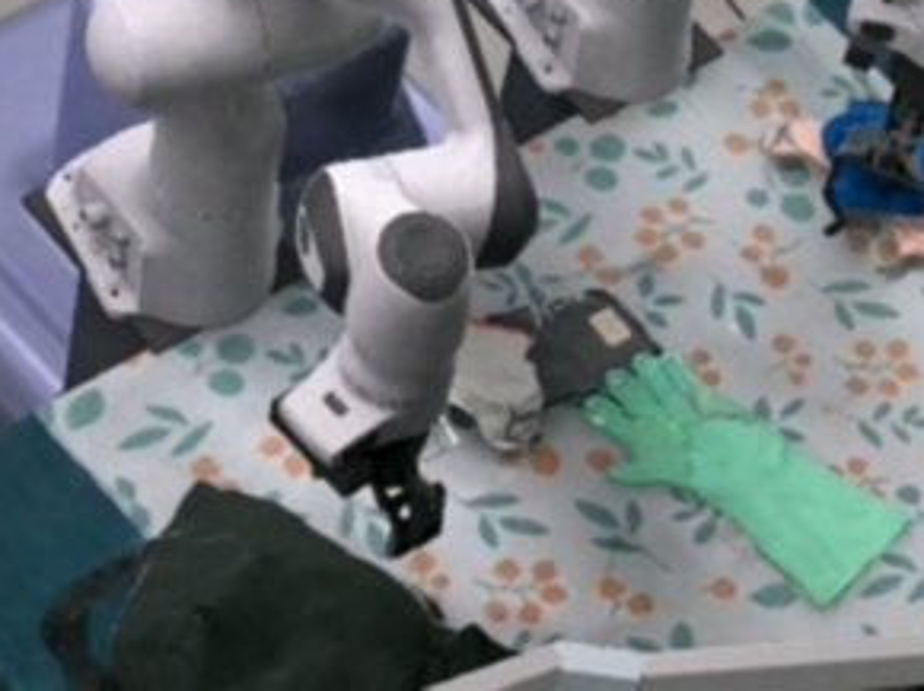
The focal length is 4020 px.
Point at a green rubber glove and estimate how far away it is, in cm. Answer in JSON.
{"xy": [696, 418], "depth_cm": 356.4}
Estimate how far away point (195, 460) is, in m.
3.427
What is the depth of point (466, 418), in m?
3.502
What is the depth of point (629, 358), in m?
3.584
